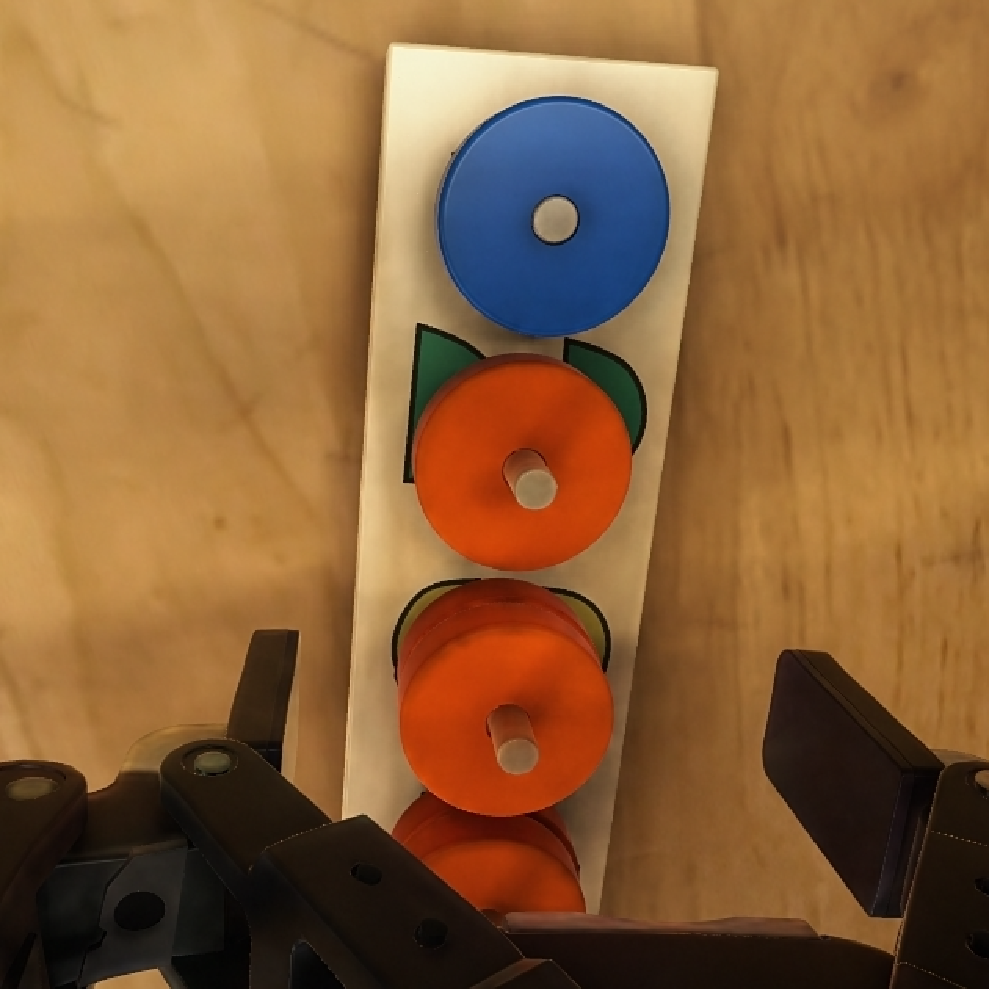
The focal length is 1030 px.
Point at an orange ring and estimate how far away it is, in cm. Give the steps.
Pixel: (463, 651)
Endpoints: (406, 758), (598, 661)
Apparent span = sqrt((598 - 406)**2 + (758 - 661)**2) = 215 px
Actual span ~ 3.6 cm
Depth = focal length * actual span / apparent span = 1030 * 3.6 / 215 = 17.2 cm
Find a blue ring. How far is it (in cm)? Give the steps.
Pixel: (619, 174)
Endpoints: (467, 300), (638, 130)
Apparent span = sqrt((638 - 467)**2 + (300 - 130)**2) = 241 px
Actual span ~ 3.6 cm
Depth = focal length * actual span / apparent span = 1030 * 3.6 / 241 = 15.4 cm
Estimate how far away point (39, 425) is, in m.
0.188
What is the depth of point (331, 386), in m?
0.189
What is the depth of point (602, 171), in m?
0.158
